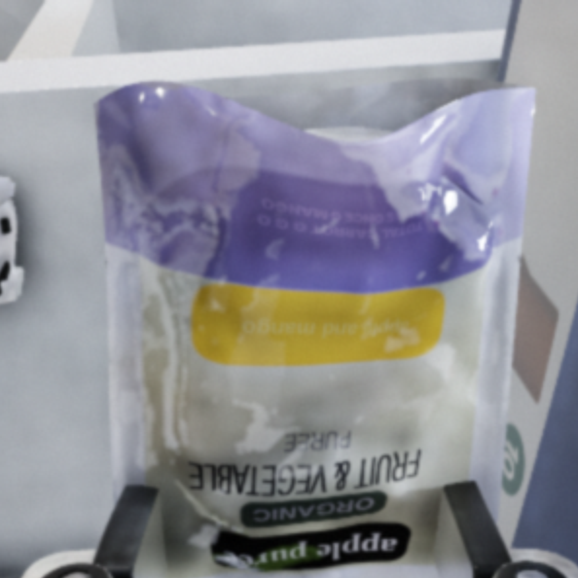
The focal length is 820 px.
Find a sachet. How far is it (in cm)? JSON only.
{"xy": [261, 253], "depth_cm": 13.0}
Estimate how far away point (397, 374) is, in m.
0.147
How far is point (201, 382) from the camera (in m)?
0.141
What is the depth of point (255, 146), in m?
0.122
